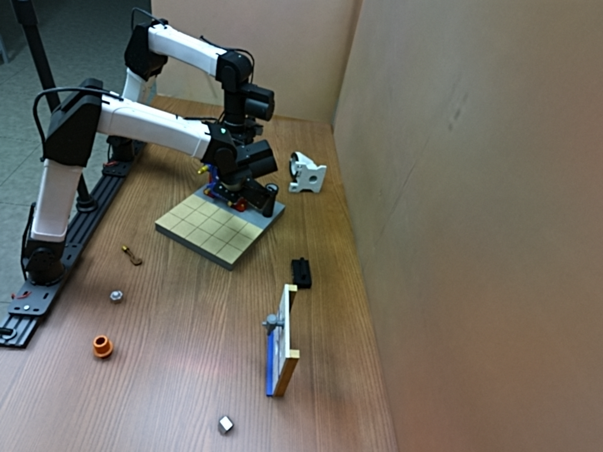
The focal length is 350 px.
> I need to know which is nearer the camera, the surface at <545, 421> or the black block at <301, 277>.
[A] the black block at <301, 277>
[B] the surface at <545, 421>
B
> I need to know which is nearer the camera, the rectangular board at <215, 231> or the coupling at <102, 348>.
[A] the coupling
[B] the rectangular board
A
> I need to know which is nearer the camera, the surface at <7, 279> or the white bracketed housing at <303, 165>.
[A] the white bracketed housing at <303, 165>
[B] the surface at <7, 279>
A
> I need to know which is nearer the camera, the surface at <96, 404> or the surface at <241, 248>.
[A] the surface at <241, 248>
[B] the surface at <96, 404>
B
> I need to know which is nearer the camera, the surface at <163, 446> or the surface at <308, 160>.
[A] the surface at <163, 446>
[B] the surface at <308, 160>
A
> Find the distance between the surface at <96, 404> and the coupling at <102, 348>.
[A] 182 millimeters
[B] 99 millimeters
B
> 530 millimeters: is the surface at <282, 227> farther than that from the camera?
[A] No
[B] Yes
B
